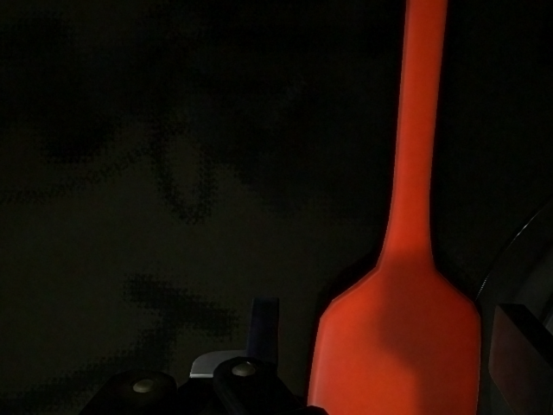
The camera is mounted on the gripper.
The point at (29, 407) is at a depth of 283mm.
From where the picture was taken, the red spatula at (403, 343) is about 254mm away.
The real-world distance between the red spatula at (403, 343) and the point at (29, 407) is approximately 176mm.
